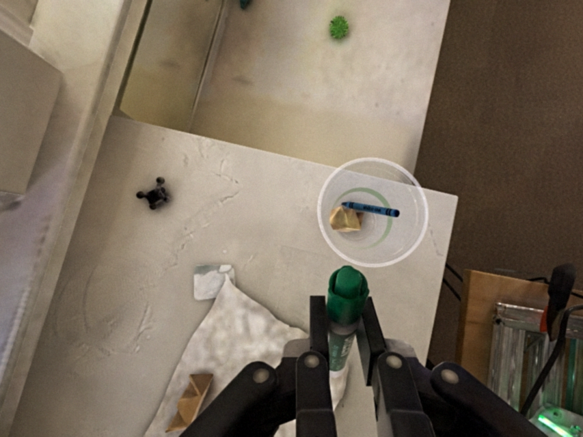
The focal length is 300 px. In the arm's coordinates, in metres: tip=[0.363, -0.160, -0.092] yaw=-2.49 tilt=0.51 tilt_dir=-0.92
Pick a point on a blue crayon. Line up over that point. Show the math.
Blue crayon: at (380, 210)
Where the gripper would land: (340, 306)
Error right in the picture ≈ 0.054 m
Error up in the picture ≈ 0.069 m
Picture right, in the arm's axes = (cos(yaw), sin(yaw)) = (cos(-2.49), sin(-2.49)) = (-0.795, -0.606)
Picture up, in the arm's axes = (-sin(yaw), cos(yaw)) = (0.606, -0.795)
Move = error right * picture right + error up * picture up = 0.054 * (-0.795, -0.606) + 0.069 * (0.606, -0.795) = (-0.001, -0.088) m
New position = tip + move = (0.363, -0.160) + (-0.001, -0.088) = (0.362, -0.248) m
Length of the move = sqrt((-0.001)^2 + (-0.088)^2) = 0.088 m
Lined up before the move (within 0.02 m)? 0.088 >= 0.02, so no
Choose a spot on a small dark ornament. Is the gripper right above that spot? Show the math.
Small dark ornament: at (156, 194)
Where the gripper would land: (340, 306)
Error right in the picture ≈ -0.199 m
Error up in the picture ≈ 0.092 m
Picture right, in the arm's axes = (cos(yaw), sin(yaw)) = (cos(-2.49), sin(-2.49)) = (-0.795, -0.606)
Picture up, in the arm's axes = (-sin(yaw), cos(yaw)) = (0.606, -0.795)
Move = error right * picture right + error up * picture up = -0.199 * (-0.795, -0.606) + 0.092 * (0.606, -0.795) = (0.214, 0.047) m
New position = tip + move = (0.363, -0.160) + (0.214, 0.047) = (0.577, -0.113) m
Length of the move = sqrt(0.214^2 + 0.047^2) = 0.219 m
Lined up (within 0.02 m)? 0.219 >= 0.02, so no
